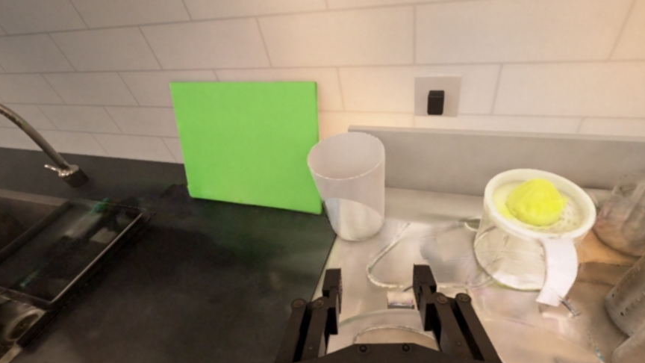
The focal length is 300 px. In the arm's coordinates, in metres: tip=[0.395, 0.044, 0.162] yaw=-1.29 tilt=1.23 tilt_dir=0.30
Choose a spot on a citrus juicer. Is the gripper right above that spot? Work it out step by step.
Citrus juicer: at (513, 193)
Where the gripper would land: (387, 347)
Gap right in the picture ≈ 0.226 m
Gap up in the picture ≈ 0.255 m
Picture right, in the arm's axes = (cos(yaw), sin(yaw)) = (cos(-1.29), sin(-1.29)) = (0.277, -0.961)
Picture up, in the arm's axes = (-sin(yaw), cos(yaw)) = (0.961, 0.277)
Move = gap right · picture right + gap up · picture up = 0.226 · (0.277, -0.961) + 0.255 · (0.961, 0.277) = (0.308, -0.147) m
New position = tip + move = (0.395, 0.044) + (0.308, -0.147) = (0.703, -0.103) m
Length of the move = √(0.308² + (-0.147)²) = 0.341 m
Lined up (within 0.02 m)? 0.341 ≥ 0.02, so no
